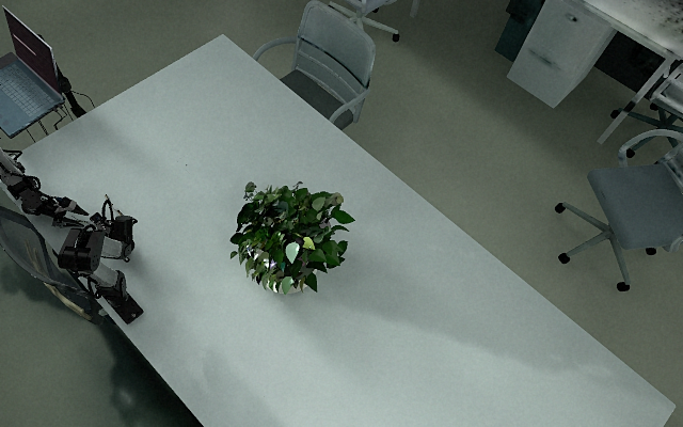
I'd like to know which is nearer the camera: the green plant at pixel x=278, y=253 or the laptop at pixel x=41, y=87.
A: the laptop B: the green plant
B
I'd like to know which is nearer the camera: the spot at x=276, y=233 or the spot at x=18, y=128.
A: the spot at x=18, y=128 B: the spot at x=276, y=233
B
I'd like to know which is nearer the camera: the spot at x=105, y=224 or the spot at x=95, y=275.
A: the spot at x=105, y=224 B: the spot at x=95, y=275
B
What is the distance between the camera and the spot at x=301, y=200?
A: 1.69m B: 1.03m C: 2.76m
A
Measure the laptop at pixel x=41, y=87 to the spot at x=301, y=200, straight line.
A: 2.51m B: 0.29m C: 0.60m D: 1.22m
D
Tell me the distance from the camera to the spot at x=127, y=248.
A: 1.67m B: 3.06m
A
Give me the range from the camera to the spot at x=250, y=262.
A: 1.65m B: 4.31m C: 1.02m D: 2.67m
A
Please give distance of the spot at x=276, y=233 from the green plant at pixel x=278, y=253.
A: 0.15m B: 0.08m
B
